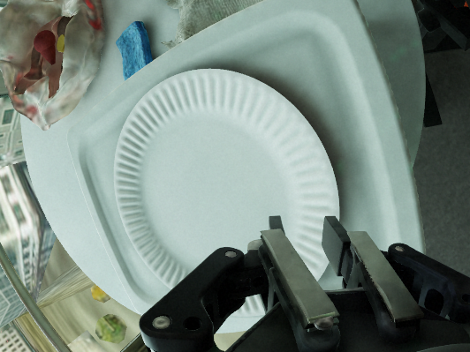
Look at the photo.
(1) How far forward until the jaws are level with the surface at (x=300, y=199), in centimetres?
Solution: It's 4.0 cm.
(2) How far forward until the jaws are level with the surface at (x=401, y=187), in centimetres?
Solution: It's 1.2 cm.
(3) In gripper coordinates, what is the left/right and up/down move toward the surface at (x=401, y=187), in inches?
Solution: The gripper should go 2.8 in to the right and 0.9 in up.
